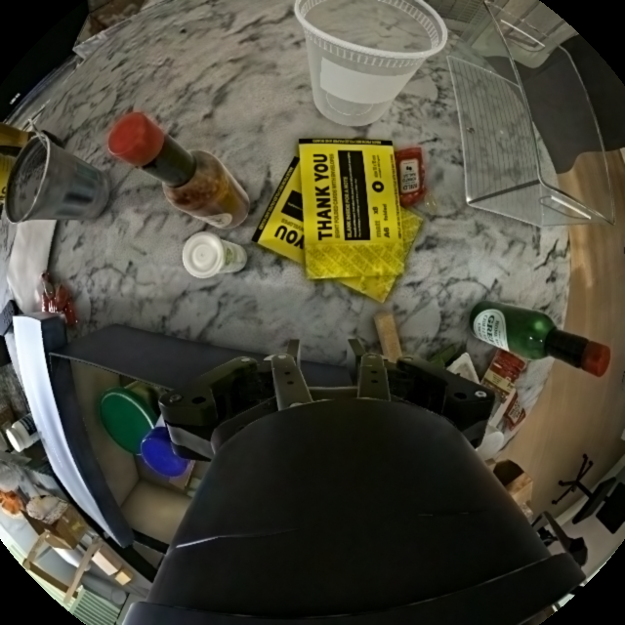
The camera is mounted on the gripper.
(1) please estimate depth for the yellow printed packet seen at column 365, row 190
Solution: 251 millimetres
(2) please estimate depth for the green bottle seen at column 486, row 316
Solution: 244 millimetres
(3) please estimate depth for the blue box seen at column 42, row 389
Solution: 187 millimetres
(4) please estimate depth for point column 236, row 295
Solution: 273 millimetres
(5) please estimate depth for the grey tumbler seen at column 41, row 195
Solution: 137 millimetres
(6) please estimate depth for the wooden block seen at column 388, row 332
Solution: 255 millimetres
